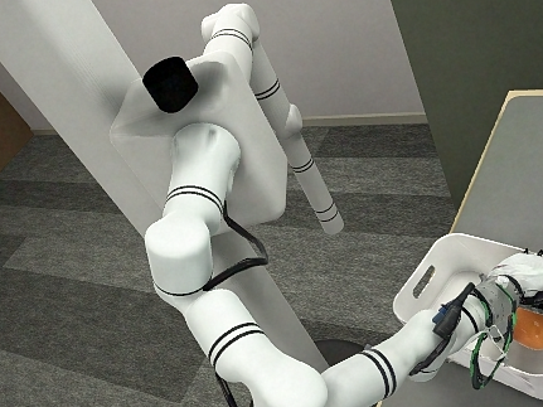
Point column 299, row 262 is how far from the camera?
Answer: Close to 2.46 m.
How much distance separates the camera from point column 300, row 292?
Answer: Approximately 2.34 m.
how far point column 282, row 247 from point column 299, row 262
Answer: About 0.13 m, straight-line.
Give me the depth of point column 282, row 247.
Answer: Its depth is about 2.56 m.
